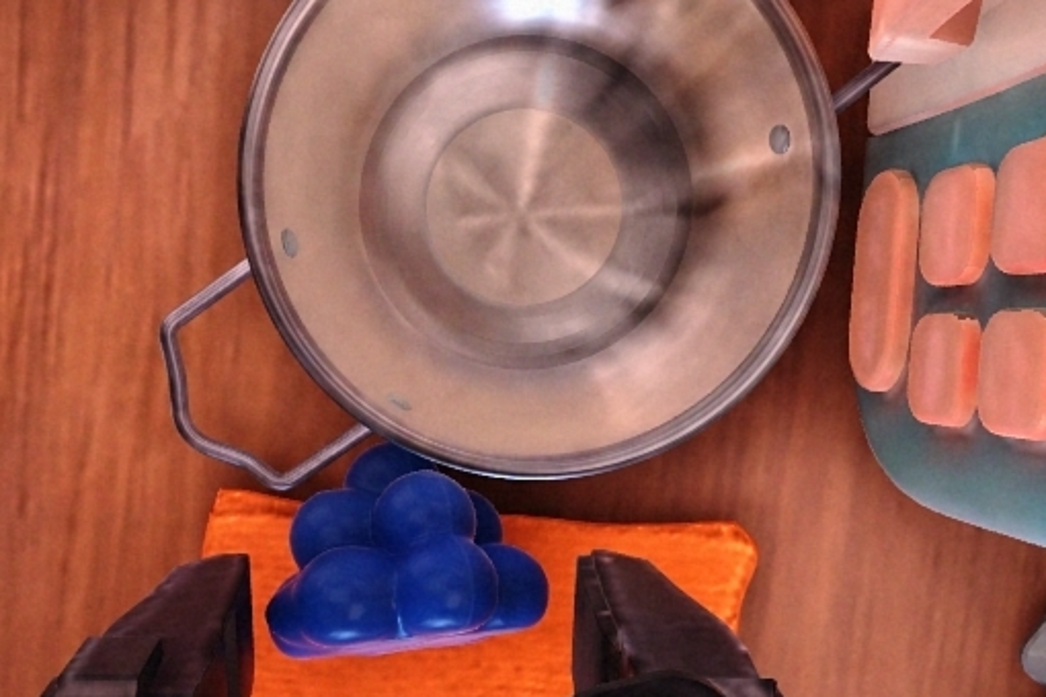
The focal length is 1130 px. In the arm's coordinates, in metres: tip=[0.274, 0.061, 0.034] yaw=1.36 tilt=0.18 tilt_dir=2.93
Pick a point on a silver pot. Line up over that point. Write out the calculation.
Silver pot: pixel (511, 206)
Where the gripper would land: (414, 585)
Offset right in the image ≈ 0.019 m
Offset up in the image ≈ 0.070 m
Image right, in the arm's axes = (cos(yaw), sin(yaw)) = (cos(1.36), sin(1.36)) = (0.209, 0.978)
Image up, in the arm's axes = (-sin(yaw), cos(yaw)) = (-0.978, 0.209)
Move = offset right × image right + offset up × image up = 0.019 × (0.209, 0.978) + 0.070 × (-0.978, 0.209) = (-0.064, 0.033) m
Target = tip + move = (0.274, 0.061) + (-0.064, 0.033) = (0.210, 0.094) m
Length of the move = √((-0.064)² + 0.033²) = 0.072 m
Lined up before the move (within 0.02 m)? 0.072 ≥ 0.02, so no
